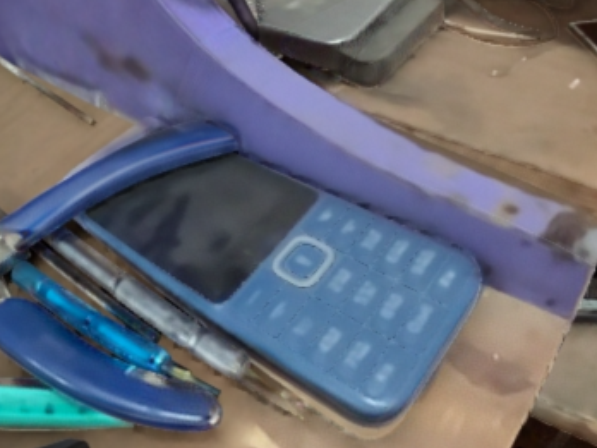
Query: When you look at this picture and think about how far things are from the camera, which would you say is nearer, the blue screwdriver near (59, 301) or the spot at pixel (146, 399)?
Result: The spot at pixel (146, 399)
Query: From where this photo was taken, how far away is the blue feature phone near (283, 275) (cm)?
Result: Approx. 16.3 cm
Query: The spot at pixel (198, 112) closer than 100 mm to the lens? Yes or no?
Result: No
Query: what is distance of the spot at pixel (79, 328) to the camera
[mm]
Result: Approx. 167 mm
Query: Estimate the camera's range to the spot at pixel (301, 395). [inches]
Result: Approx. 5.9 in
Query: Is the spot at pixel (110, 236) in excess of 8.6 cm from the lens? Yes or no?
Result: Yes
